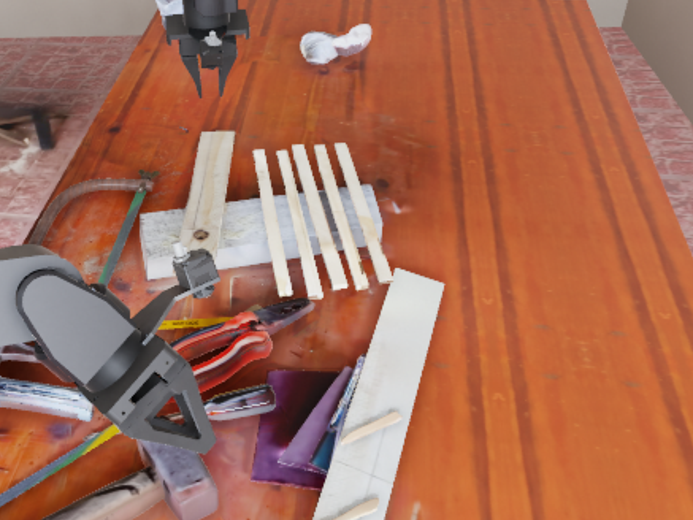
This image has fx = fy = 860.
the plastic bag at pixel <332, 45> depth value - 145.8 cm.
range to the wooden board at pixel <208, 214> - 103.4 cm.
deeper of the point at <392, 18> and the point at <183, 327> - The point at <392, 18>.
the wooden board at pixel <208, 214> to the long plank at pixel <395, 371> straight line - 31.0 cm.
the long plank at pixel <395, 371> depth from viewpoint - 88.4 cm.
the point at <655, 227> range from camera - 113.2 cm.
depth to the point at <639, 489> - 81.3 cm.
